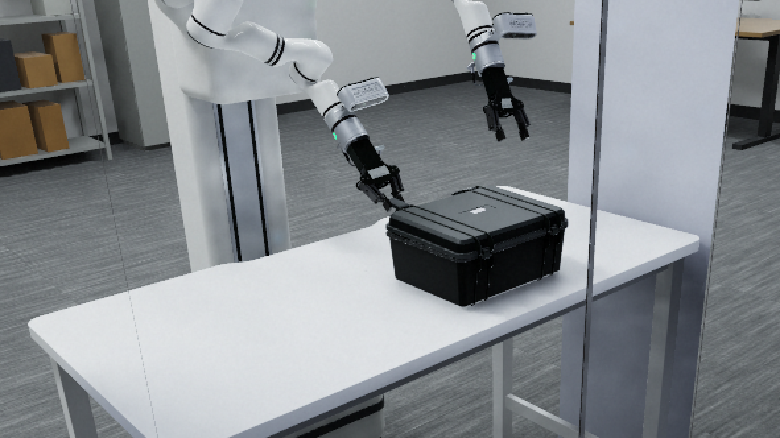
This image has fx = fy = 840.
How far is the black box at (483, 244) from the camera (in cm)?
154.0
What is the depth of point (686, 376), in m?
1.905
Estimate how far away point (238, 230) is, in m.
2.025
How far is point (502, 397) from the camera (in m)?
2.334
